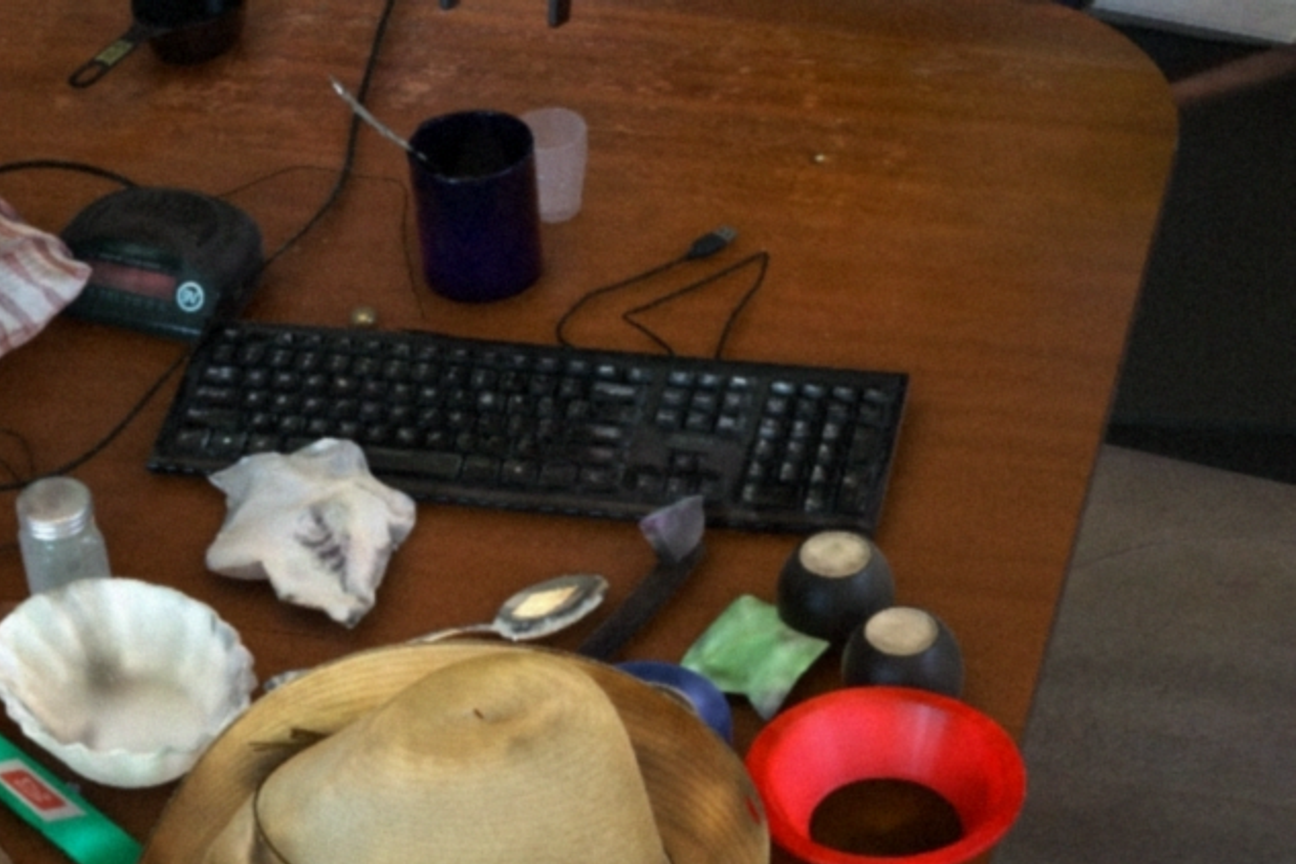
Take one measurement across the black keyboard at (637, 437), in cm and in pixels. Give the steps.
Real span: about 45.2 cm
Endpoints: (172, 399), (893, 458)
Span in pixels = sqrt((893 - 172)^2 + (458 - 399)^2) = 723 px
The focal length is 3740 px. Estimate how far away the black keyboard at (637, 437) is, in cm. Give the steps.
Depth = focal length * real span / span in pixels = 3740 * 45.2 / 723 = 233.8 cm
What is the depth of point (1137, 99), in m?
2.534
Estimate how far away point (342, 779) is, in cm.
188.9
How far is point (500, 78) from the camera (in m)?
2.620
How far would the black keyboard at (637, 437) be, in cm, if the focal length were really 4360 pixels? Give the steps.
Depth = focal length * real span / span in pixels = 4360 * 45.2 / 723 = 272.6 cm
